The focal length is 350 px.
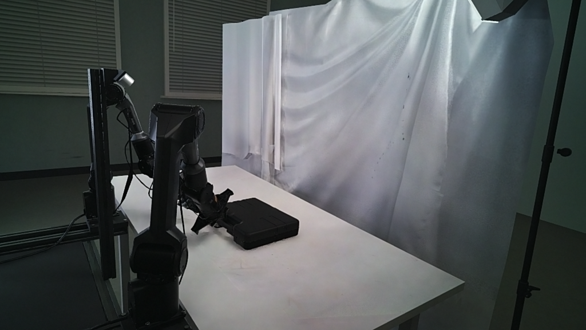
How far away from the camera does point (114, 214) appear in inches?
46.10

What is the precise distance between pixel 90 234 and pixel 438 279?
106.5cm

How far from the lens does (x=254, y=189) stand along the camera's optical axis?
1632mm

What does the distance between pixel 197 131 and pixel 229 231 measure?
1.562 ft

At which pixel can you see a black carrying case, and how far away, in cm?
[272,224], 111.8 cm

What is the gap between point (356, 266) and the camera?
1.012 meters

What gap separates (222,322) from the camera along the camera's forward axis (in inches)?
29.12

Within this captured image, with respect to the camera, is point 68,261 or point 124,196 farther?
point 124,196

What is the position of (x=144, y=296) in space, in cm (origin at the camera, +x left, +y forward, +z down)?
(28.0, 66.4, 24.8)

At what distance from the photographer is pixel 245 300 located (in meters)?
0.819

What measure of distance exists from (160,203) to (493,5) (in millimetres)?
748

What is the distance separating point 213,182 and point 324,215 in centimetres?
60.8

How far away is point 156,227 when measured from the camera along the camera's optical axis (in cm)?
67.1

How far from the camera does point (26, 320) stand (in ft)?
2.424

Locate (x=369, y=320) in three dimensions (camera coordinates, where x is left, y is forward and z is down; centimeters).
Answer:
(-17.0, 78.1, 34.5)

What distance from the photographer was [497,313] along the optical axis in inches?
81.75

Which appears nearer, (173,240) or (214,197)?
(173,240)
